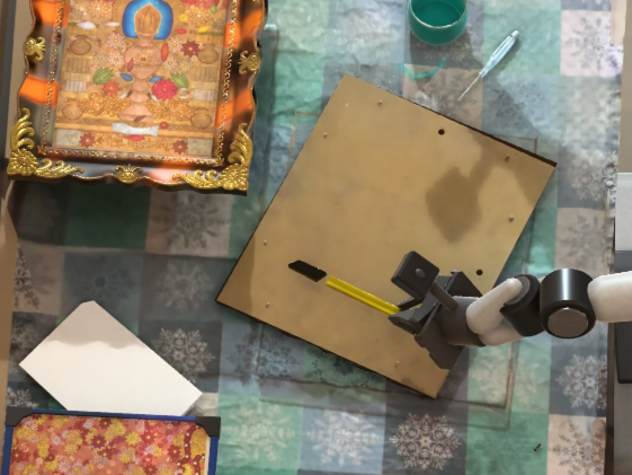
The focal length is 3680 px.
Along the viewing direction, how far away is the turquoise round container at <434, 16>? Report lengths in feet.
About 15.2 ft
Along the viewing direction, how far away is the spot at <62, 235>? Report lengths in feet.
About 14.7 ft
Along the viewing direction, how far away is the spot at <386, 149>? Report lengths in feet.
About 14.8 ft
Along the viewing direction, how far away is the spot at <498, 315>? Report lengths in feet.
About 13.9 ft
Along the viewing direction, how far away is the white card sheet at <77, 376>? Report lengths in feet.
About 14.4 ft
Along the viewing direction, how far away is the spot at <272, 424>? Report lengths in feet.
About 14.4 ft
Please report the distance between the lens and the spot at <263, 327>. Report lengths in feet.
About 14.5 ft
